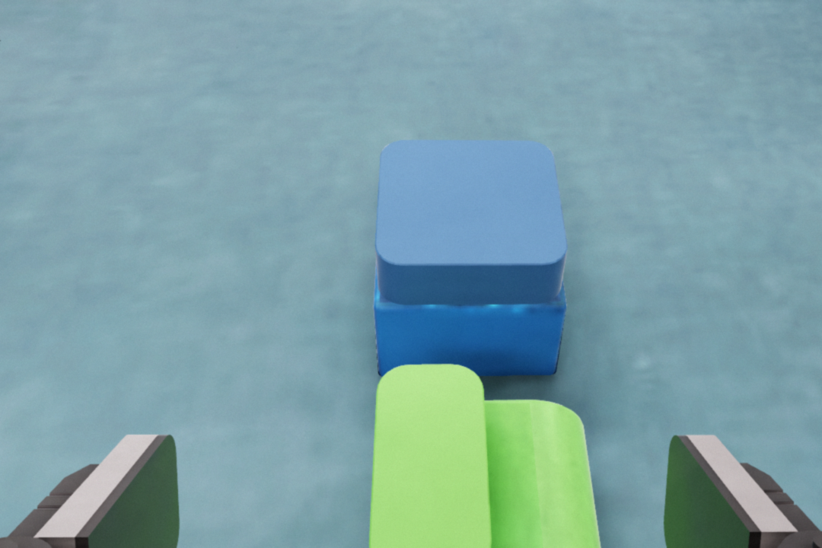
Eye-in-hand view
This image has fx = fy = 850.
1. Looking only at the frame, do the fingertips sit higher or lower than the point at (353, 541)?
higher
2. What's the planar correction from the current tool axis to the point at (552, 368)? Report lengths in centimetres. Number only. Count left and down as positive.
-4.4, 2.7
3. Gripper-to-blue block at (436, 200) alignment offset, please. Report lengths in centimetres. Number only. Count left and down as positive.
-0.3, -3.4
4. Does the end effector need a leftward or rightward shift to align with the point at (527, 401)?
right
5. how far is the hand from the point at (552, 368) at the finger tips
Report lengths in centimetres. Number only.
15.1
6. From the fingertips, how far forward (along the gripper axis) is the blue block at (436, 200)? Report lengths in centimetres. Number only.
13.5
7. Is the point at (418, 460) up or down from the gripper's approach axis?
down
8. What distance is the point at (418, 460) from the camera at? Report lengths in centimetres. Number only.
21.4
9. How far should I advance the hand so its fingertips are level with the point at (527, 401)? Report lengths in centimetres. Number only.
9.3
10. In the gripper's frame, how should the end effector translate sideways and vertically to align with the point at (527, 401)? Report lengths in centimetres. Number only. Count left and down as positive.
-2.9, 2.1
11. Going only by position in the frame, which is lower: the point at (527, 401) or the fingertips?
the fingertips
